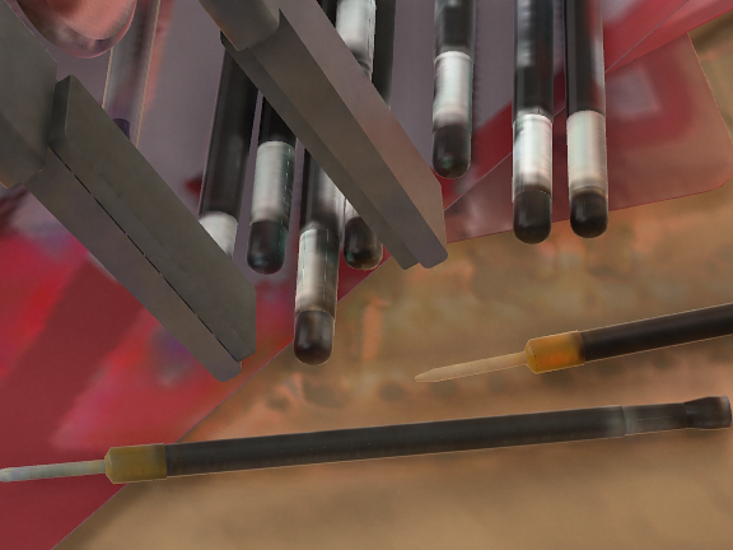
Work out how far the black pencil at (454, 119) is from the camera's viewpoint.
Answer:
48.4 centimetres.
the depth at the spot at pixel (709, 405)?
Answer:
46.1 centimetres.
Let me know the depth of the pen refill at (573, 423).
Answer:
45.7 centimetres.
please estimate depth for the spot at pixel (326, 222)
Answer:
47.2 centimetres.
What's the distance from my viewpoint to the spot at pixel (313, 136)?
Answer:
38.2 centimetres.
